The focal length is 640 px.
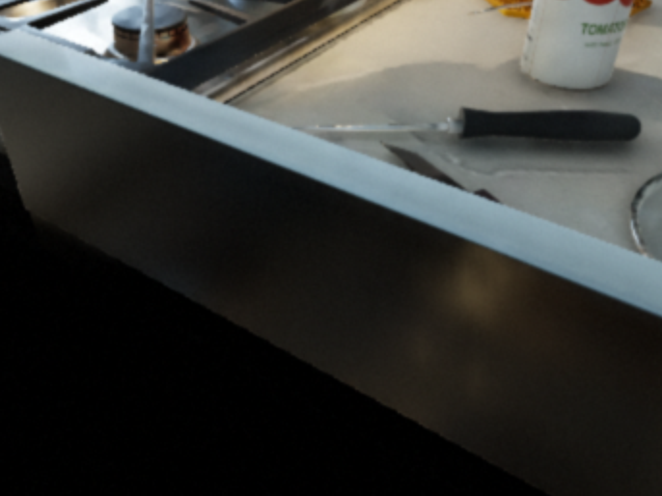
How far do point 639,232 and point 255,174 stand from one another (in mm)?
230

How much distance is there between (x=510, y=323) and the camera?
210 mm

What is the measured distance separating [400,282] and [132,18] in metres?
0.455

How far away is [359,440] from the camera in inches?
12.40

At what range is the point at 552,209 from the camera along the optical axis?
38.1 centimetres

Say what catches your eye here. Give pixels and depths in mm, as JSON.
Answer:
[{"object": "black handled utensil", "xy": [552, 130], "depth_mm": 425}]

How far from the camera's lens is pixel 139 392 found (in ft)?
1.445

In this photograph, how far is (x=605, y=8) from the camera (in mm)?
452

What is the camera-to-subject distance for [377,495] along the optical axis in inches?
13.16

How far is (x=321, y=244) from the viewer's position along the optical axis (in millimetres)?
241

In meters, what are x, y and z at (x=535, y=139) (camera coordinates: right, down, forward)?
(0.144, -0.078, 0.442)

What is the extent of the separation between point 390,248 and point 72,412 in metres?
0.515

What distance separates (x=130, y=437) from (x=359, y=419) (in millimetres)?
262

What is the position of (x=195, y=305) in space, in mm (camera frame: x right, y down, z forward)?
(-69, 28, 332)

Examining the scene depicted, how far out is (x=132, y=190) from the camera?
29.5 cm

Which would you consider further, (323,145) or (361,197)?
(323,145)
